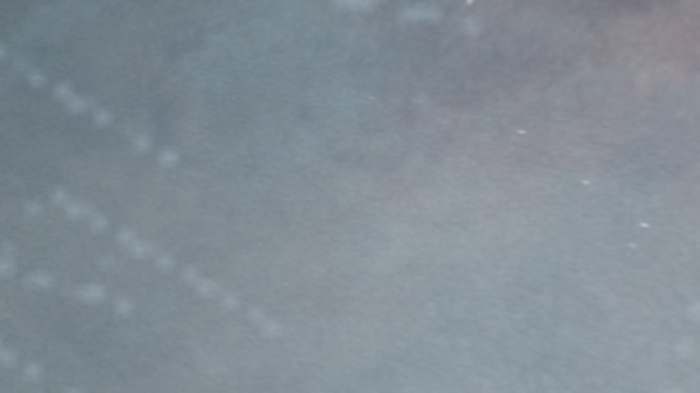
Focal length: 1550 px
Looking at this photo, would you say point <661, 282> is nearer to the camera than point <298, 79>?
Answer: Yes
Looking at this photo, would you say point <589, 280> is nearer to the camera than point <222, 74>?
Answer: Yes
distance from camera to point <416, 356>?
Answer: 0.294 metres
